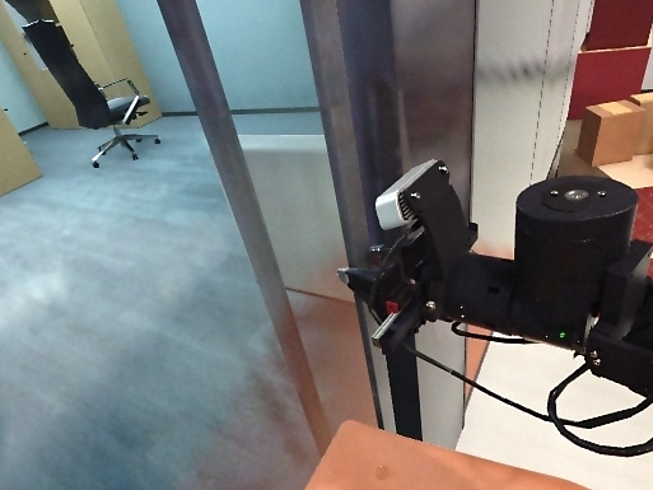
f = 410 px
Q: Quick one: depth of the stacked carton at (614, 23) in centimeters?
A: 133.4 centimetres
Q: Is the spot at pixel (451, 119) or is the spot at pixel (335, 77) the farther one from the camera?
A: the spot at pixel (451, 119)
Q: How far apart, point to point, are the stacked carton at (614, 23) and the spot at pixel (620, 31) in centimeters?
A: 3.1 centimetres
